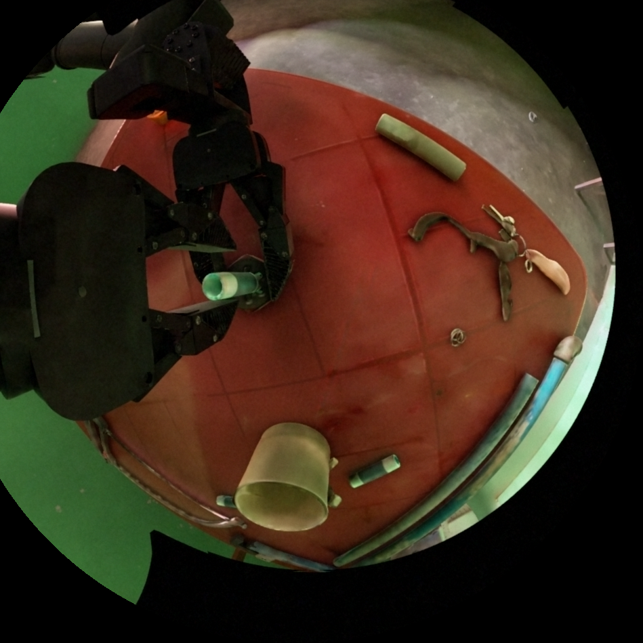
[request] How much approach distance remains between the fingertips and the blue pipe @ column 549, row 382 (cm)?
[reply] 3.3 centimetres.
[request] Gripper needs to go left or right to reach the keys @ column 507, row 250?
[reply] Right.
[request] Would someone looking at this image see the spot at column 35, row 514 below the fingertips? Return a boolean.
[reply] True.
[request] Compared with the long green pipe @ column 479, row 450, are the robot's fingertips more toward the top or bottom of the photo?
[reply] Top.
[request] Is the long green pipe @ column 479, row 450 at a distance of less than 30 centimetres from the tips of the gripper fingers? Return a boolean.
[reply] False
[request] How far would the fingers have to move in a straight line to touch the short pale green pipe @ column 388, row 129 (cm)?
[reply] 22.8 centimetres.
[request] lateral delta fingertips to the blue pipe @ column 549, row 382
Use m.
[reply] Right: 0.408 metres.
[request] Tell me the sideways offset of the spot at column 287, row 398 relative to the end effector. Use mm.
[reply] Right: 41 millimetres.
